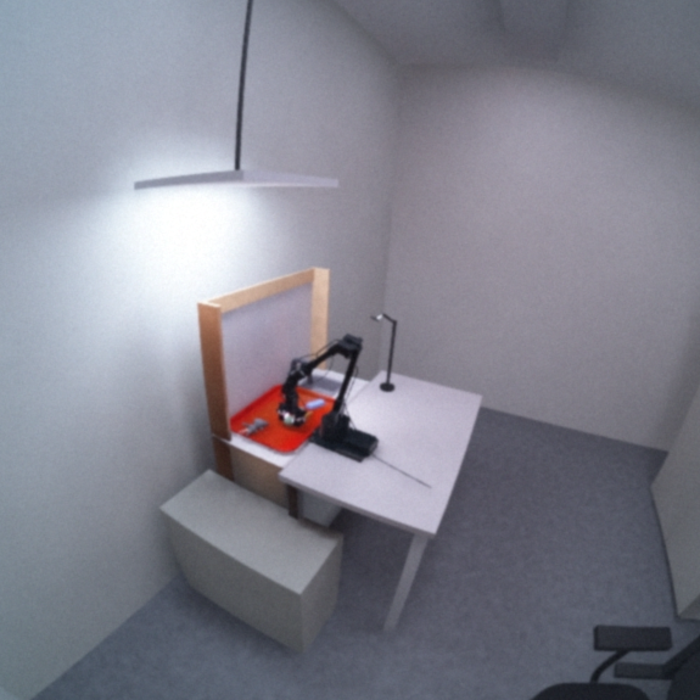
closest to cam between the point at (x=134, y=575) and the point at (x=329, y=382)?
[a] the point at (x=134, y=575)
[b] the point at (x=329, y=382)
a

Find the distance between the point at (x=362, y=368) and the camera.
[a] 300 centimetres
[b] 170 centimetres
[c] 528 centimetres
a

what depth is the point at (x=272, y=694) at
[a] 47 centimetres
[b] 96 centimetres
b

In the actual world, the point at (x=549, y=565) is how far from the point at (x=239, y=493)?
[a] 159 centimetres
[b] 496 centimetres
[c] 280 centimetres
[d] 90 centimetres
a

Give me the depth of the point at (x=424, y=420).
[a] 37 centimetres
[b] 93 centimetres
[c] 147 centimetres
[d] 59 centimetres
c

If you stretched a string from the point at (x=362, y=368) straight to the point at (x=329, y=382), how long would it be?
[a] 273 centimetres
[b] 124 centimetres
b

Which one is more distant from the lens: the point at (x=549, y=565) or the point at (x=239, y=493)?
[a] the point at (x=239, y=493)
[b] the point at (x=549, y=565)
b

